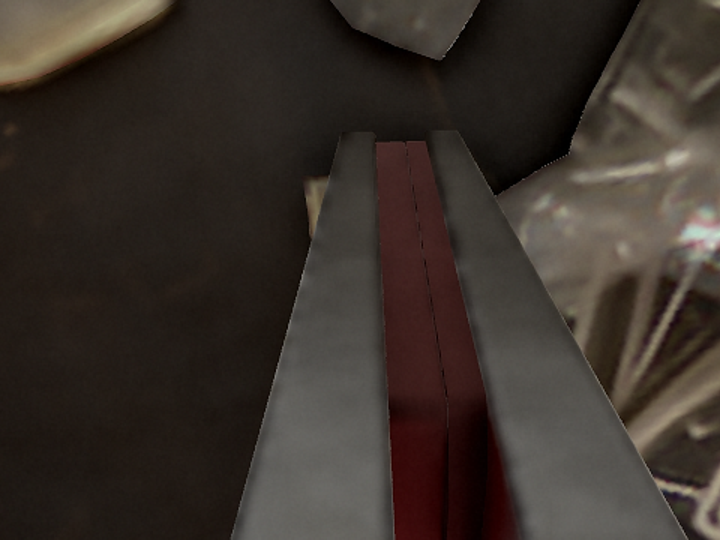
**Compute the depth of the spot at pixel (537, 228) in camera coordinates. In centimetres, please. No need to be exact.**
8

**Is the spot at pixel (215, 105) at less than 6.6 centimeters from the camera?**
no

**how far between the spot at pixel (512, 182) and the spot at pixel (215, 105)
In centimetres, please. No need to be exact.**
4

